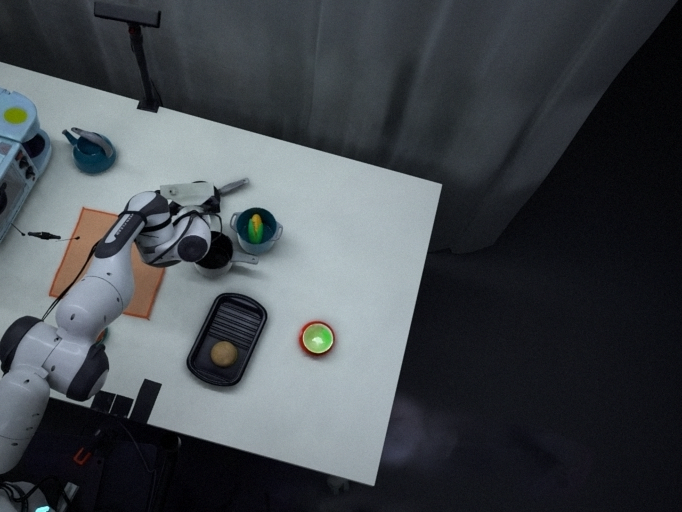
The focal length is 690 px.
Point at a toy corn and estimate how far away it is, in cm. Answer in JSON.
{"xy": [254, 232], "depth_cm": 197.0}
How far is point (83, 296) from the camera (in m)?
1.389
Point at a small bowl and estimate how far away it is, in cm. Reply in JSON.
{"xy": [319, 341], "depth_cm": 191.7}
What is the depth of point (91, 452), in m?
1.783
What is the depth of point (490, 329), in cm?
282.9
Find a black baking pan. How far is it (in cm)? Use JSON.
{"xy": [243, 312], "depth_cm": 192.8}
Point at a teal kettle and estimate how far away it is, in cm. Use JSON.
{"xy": [96, 145], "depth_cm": 207.1}
